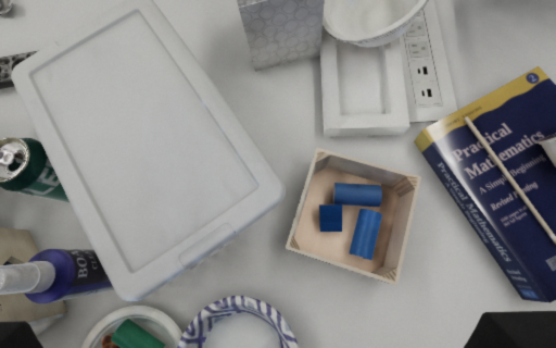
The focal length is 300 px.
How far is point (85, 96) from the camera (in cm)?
36.0
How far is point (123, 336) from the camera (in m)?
0.36
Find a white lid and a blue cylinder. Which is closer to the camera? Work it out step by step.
White lid: at (138, 197), depth ≈ 32.5 cm
Blue cylinder: at (366, 246), depth ≈ 37.2 cm
Depths: 32.5 < 37.2
Answer: white lid
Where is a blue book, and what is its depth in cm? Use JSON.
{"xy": [523, 239], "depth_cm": 35.2}
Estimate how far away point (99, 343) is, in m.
0.39
